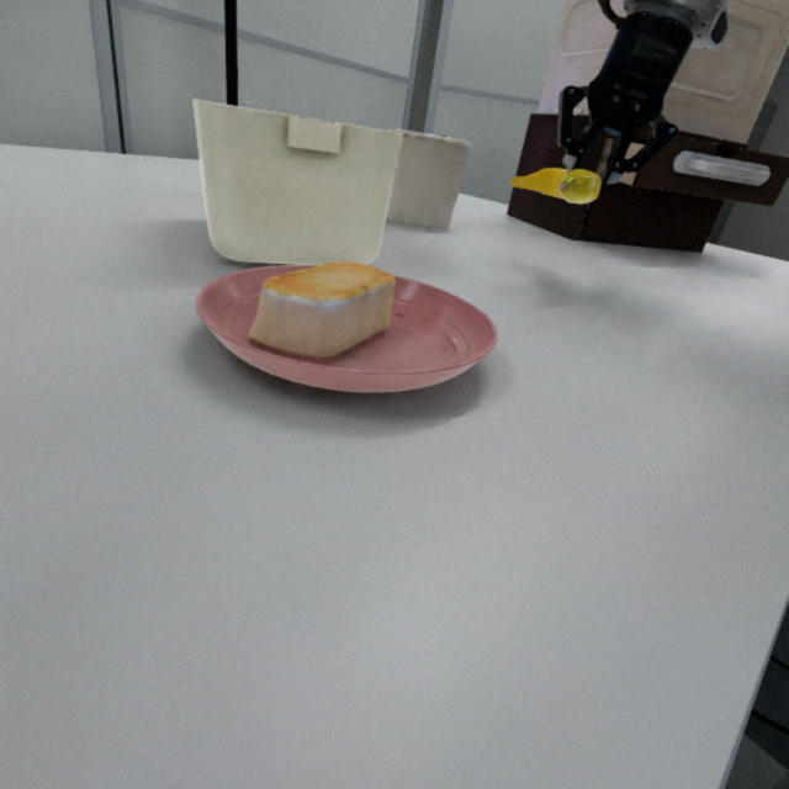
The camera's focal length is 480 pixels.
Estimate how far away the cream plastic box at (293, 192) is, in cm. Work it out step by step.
True span ~ 17.6 cm
Edges: (201, 177), (388, 208)
Span in pixels = sqrt((388 - 201)**2 + (208 - 177)**2) = 190 px
Distance from the camera = focal length * true span / span in pixels = 480 * 17.6 / 190 = 44.5 cm
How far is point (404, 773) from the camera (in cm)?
11.8
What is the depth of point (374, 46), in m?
1.546
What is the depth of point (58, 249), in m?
0.437
